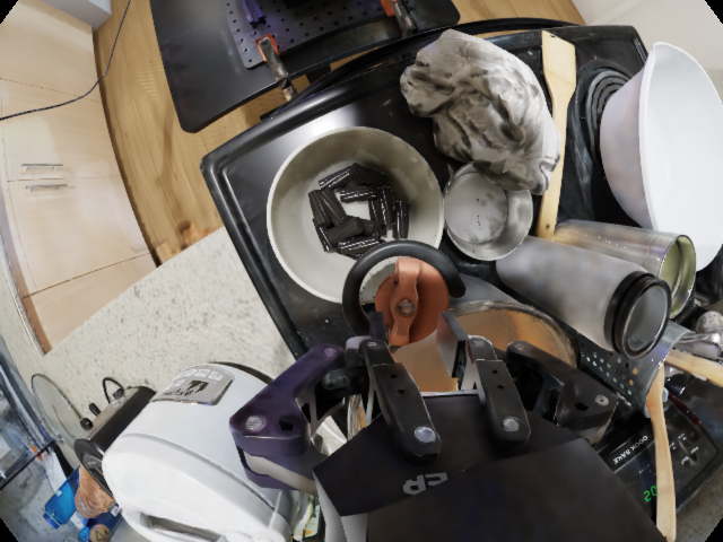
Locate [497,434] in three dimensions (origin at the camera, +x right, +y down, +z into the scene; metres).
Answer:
(0.036, 0.044, 0.067)

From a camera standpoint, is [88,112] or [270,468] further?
[88,112]

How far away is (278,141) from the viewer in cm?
32.4

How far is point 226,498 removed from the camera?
0.216 m

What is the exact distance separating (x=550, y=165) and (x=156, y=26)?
2.430 ft

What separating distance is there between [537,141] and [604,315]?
179 mm

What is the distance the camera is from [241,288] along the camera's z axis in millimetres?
411

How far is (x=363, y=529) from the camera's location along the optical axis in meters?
0.039

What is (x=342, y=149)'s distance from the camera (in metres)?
0.273

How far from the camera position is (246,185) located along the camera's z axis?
336mm

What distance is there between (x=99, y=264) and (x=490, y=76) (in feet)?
4.275

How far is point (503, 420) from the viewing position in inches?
2.79

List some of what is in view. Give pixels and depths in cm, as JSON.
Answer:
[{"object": "white cloth", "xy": [455, 71], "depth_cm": 23.0}, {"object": "glass lid", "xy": [64, 424], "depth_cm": 47.7}, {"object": "white bottle", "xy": [582, 288], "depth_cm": 18.8}]

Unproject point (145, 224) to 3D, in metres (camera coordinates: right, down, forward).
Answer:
(-1.087, -0.235, 1.232)

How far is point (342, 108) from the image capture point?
315 mm

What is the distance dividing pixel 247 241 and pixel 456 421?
32.3 cm

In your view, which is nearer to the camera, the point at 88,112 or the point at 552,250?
the point at 552,250

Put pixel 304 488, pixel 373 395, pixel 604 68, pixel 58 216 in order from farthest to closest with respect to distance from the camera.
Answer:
pixel 58 216, pixel 604 68, pixel 373 395, pixel 304 488
